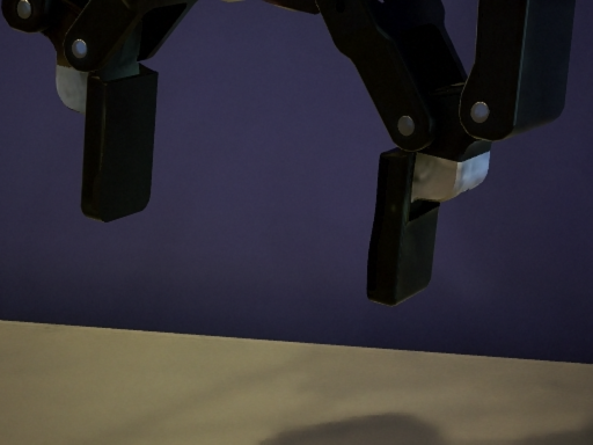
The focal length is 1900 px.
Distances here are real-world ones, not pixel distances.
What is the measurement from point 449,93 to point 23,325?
0.28 metres

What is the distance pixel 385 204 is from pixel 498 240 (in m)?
0.24

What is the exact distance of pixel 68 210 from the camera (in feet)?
2.23

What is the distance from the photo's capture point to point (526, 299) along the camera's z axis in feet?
2.20

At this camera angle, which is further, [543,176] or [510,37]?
[543,176]

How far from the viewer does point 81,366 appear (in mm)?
627

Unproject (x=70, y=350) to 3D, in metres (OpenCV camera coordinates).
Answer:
(-0.077, 0.043, 0.642)

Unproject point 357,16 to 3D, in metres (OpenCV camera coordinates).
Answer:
(0.013, -0.045, 0.419)

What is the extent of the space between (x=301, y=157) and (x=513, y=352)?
0.10 meters

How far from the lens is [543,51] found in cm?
41.4

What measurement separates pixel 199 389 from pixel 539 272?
0.443ft

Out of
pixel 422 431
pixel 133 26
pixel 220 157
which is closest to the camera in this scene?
pixel 133 26

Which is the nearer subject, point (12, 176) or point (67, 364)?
point (67, 364)

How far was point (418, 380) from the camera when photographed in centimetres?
62.3

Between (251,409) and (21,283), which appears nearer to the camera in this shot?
(251,409)

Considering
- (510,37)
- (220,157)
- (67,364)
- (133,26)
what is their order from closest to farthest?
(510,37), (133,26), (67,364), (220,157)

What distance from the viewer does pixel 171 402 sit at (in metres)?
0.60

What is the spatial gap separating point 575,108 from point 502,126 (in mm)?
247

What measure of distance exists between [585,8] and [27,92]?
0.646ft

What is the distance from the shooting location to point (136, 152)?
0.49 m

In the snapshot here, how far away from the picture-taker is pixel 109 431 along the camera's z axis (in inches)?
22.50

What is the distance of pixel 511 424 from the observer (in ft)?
1.93

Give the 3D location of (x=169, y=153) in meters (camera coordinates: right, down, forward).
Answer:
(-0.045, -0.024, 0.671)
